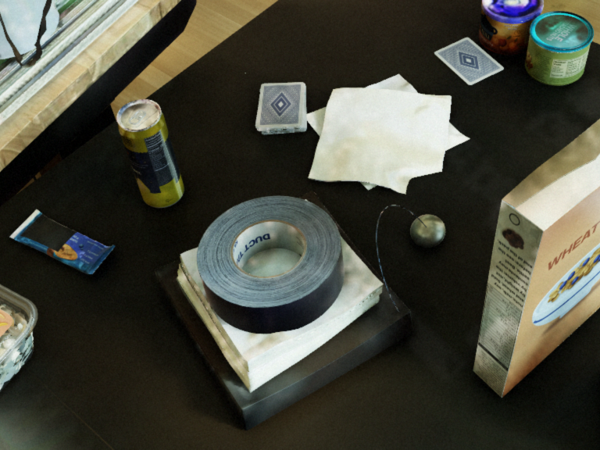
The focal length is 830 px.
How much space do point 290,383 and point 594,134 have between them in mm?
394

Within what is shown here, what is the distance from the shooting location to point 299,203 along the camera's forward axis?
92.0 centimetres

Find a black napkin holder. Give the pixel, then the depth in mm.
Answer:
[380, 330], 902 mm

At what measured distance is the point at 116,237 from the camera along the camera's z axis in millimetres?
1062

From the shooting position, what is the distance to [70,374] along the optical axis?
94.2cm

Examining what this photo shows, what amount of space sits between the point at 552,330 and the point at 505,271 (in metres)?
0.159

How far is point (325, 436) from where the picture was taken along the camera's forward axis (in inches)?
34.29

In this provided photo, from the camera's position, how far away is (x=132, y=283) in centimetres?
101.4

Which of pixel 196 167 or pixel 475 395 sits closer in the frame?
pixel 475 395

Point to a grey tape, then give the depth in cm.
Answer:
[303,302], 83.8 cm

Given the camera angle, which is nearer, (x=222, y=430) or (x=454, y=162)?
(x=222, y=430)

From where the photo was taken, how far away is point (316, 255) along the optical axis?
86.7 cm

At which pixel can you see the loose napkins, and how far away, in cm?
(357, 143), 111.1 cm

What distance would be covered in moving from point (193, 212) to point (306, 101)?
0.807 feet

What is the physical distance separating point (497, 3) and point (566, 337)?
1.715ft

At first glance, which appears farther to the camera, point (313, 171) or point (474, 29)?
point (474, 29)

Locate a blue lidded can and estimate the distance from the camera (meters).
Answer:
(519, 33), 1.187 meters

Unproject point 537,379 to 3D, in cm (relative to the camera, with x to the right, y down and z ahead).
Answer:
(25.6, 16.6, 89.2)

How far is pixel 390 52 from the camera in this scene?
1.242 m

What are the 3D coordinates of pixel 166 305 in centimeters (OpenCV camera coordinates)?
(-15.9, 9.6, 99.0)

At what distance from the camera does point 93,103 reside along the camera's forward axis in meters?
1.254

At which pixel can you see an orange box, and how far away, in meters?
(568, 268), 0.764 meters
